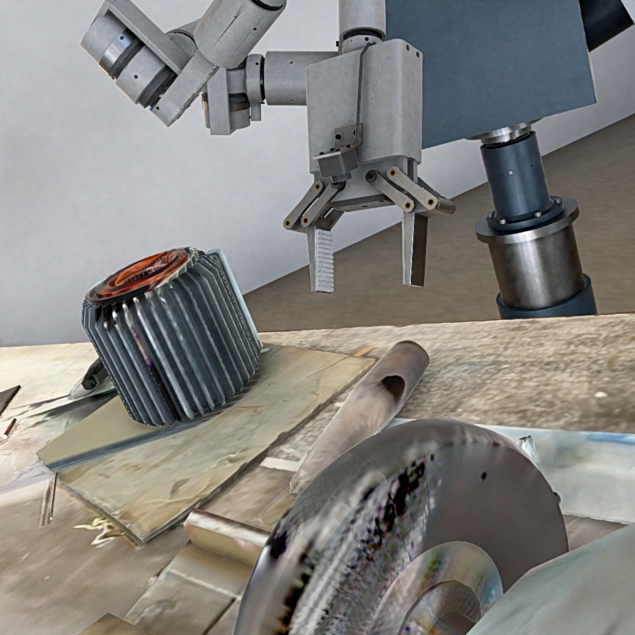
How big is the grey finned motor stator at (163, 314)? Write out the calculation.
Real span ≈ 17.9 cm
Edge pixels: (140, 259), (204, 409)
Span in the image = √((204 - 140)² + (409 - 259)²) = 163 px
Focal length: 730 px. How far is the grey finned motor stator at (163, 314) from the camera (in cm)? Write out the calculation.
Depth = focal length · real span / span in the image = 730 · 17.9 / 163 = 80.2 cm
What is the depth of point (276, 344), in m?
0.860
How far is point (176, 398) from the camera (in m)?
0.742
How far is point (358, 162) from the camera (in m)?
0.602
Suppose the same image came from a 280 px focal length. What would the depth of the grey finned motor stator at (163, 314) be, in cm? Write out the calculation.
Depth = focal length · real span / span in the image = 280 · 17.9 / 163 = 30.7 cm
